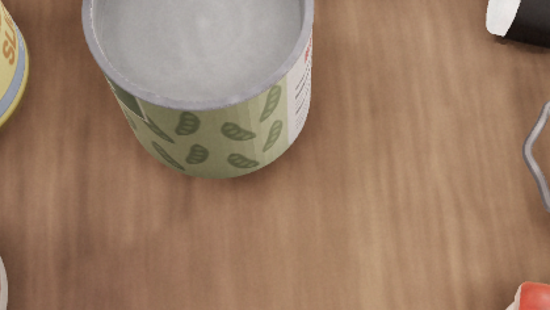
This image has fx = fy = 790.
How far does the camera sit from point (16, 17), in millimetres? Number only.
289

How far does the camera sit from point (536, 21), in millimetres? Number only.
260

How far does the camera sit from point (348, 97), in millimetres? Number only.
275

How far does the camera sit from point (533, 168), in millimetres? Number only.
225

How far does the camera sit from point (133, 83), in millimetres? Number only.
227

